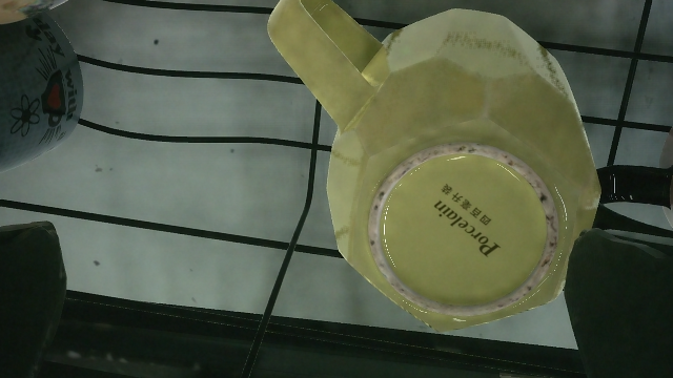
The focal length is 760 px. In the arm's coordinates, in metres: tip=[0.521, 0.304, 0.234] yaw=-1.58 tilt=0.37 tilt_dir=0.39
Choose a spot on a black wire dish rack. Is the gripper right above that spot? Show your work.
Black wire dish rack: pixel (405, 348)
Where the gripper would land: (398, 23)
Error right in the image ≈ 0.012 m
Error up in the image ≈ -0.086 m
Image right, in the arm's axes = (cos(yaw), sin(yaw)) = (cos(-1.58), sin(-1.58)) = (-0.009, -1.000)
Image up, in the arm's axes = (-sin(yaw), cos(yaw)) = (1.000, -0.009)
Move = error right · image right + error up · image up = 0.012 · (-0.009, -1.000) + (-0.086) · (1.000, -0.009) = (-0.086, -0.011) m
New position = tip + move = (0.521, 0.304) + (-0.086, -0.011) = (0.435, 0.293) m
Distance to move = √((-0.086)² + (-0.011)²) = 0.087 m
Lined up (within 0.02 m)? 0.087 ≥ 0.02, so no
